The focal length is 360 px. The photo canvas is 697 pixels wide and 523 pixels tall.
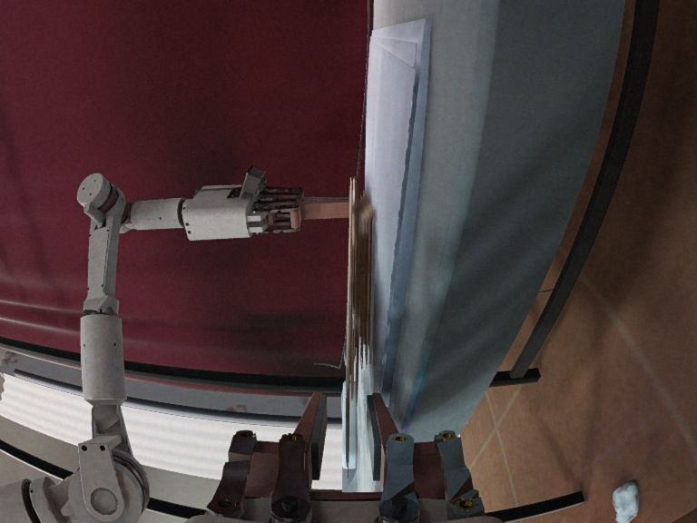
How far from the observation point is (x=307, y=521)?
7.4 cm

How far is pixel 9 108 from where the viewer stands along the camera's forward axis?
567 millimetres

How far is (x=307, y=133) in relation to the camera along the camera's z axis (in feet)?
2.116

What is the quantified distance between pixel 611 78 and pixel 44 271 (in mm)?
1292

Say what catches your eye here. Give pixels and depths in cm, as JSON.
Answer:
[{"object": "white tissue", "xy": [624, 494], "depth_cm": 36.3}, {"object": "large paper sheet", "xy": [394, 109], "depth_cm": 15.0}, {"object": "tan envelope", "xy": [348, 339], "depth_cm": 18.0}]

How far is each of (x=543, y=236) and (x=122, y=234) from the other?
0.932 meters

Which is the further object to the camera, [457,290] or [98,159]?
[98,159]

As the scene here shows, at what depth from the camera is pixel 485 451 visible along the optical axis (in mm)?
1026

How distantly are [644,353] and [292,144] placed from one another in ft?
2.371

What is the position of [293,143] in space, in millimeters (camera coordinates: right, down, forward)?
(-105, -227, 653)

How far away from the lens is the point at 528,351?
0.682m

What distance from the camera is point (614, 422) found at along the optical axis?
17.91 inches

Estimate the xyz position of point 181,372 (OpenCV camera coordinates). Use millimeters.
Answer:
(-398, 264, 756)

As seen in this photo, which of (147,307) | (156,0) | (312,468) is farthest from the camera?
(147,307)

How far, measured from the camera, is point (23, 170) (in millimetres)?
669

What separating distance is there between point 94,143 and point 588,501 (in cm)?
129.9

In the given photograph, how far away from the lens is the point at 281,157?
66.8 centimetres

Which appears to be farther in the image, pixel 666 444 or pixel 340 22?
pixel 340 22
